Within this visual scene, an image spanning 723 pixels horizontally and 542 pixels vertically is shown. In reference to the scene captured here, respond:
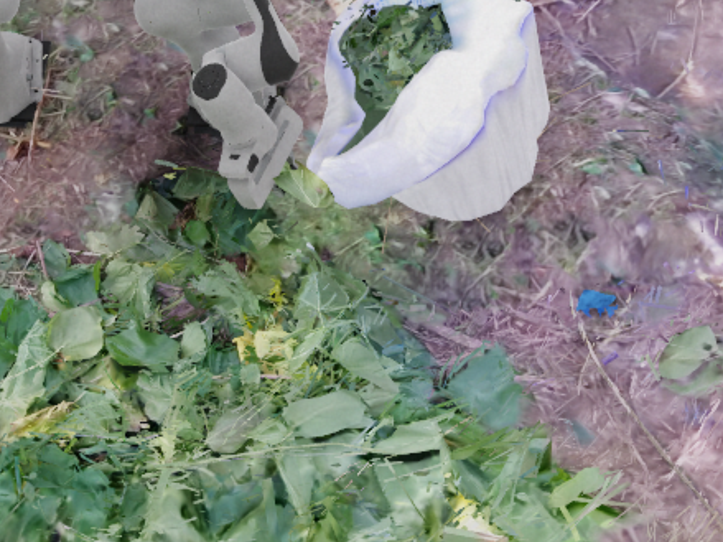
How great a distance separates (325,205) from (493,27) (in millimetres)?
459

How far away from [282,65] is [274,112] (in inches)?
5.15

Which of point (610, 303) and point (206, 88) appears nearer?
point (206, 88)

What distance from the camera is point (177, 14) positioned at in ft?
15.470

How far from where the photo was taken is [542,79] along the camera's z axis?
4.748m

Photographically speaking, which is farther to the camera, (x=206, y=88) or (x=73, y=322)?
(x=73, y=322)

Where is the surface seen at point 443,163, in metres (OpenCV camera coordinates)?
(0.150, -0.195, 4.464)

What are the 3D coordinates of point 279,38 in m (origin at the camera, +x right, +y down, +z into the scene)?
(-0.144, -0.407, 4.296)

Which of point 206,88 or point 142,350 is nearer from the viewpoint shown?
point 206,88

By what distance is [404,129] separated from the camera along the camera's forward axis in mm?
4492

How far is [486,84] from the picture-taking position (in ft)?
14.641

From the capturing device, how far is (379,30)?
182.64 inches

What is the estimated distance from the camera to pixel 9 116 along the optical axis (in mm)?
5089

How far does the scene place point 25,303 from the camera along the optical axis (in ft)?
15.575

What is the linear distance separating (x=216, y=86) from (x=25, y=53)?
3.263 feet

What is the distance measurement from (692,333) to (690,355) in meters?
0.045

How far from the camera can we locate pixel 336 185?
454.5 centimetres
